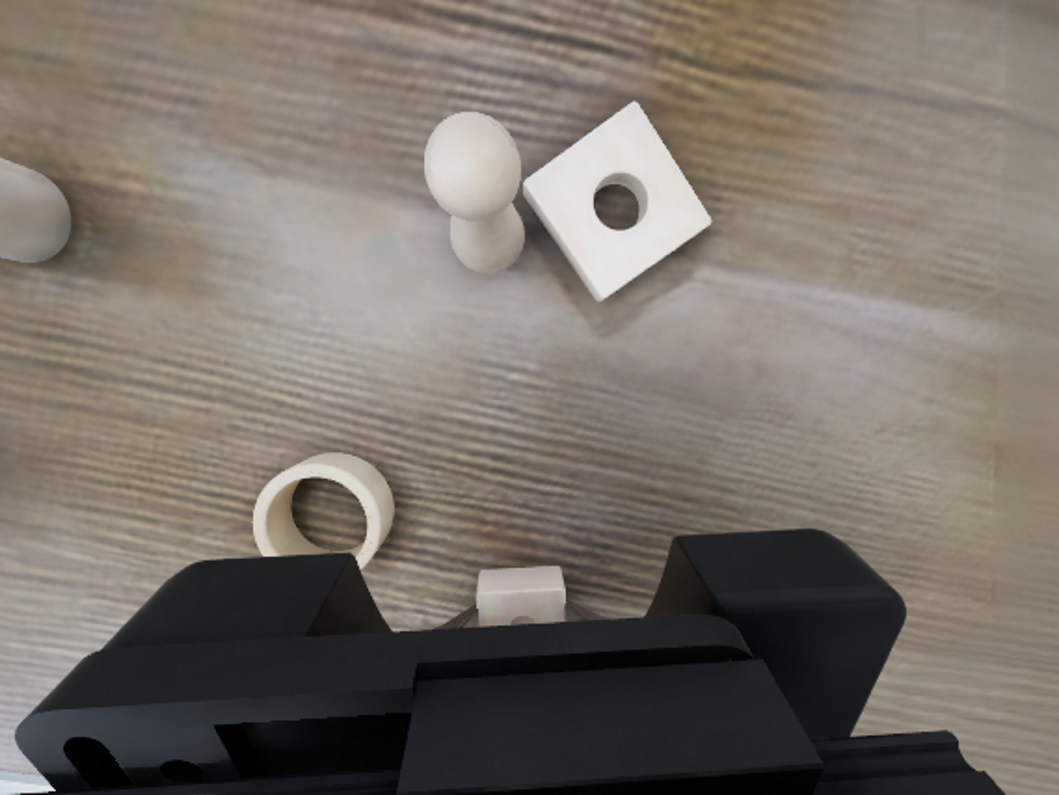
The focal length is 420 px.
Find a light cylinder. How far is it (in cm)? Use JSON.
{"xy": [8, 209], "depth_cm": 11.7}
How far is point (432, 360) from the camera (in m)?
0.143
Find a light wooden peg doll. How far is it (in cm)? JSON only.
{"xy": [471, 151], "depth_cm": 7.9}
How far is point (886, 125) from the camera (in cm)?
14.0
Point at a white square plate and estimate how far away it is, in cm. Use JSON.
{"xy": [607, 162], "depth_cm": 12.9}
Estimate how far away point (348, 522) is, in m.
0.149
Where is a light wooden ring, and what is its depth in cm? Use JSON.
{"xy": [276, 538], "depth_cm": 13.6}
